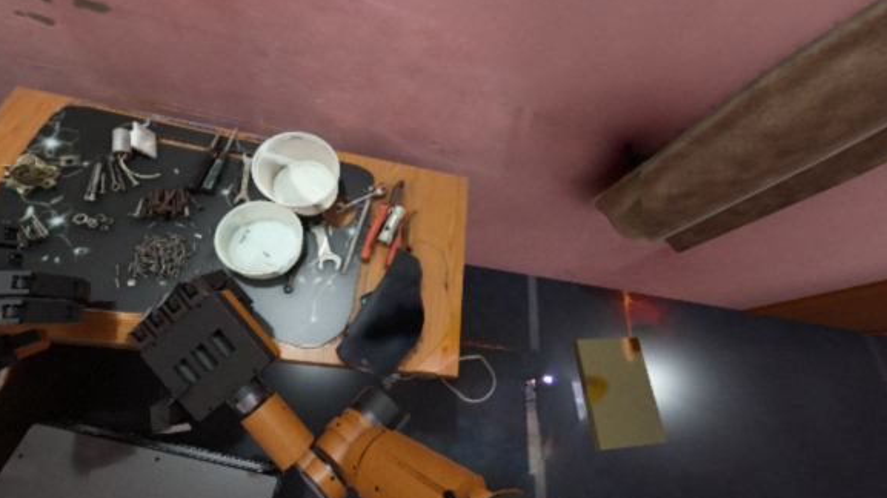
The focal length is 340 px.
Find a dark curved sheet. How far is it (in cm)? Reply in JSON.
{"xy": [386, 306], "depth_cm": 62.6}
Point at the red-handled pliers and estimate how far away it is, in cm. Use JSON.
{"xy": [368, 246], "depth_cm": 69.4}
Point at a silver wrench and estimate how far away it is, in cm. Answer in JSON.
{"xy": [318, 231], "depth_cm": 69.1}
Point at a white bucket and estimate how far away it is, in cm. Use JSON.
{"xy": [292, 171], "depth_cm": 72.6}
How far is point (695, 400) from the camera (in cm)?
159.0
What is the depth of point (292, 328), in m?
0.614
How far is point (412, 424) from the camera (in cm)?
127.3
